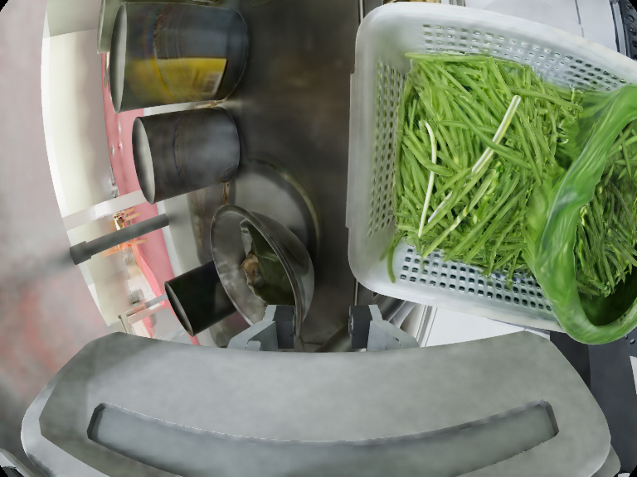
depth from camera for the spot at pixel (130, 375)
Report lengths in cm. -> 6.8 cm.
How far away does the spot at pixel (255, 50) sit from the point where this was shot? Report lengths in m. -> 0.259 m.
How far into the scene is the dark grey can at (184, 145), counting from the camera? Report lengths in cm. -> 27.5 cm.
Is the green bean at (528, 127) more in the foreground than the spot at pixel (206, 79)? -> Yes.
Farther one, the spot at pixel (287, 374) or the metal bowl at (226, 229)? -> The metal bowl at (226, 229).
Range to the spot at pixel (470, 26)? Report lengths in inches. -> 5.4 in.
